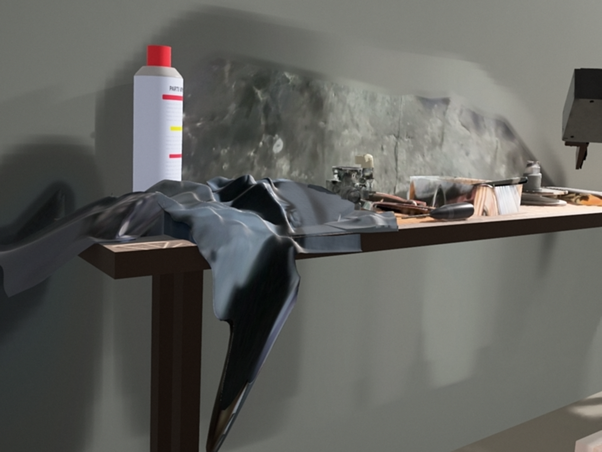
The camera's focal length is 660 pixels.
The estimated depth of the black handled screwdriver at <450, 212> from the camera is 105 cm.
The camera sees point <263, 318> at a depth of 77 cm.
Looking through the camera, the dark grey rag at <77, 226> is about 78 cm away.
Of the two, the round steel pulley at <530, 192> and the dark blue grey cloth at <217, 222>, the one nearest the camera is the dark blue grey cloth.
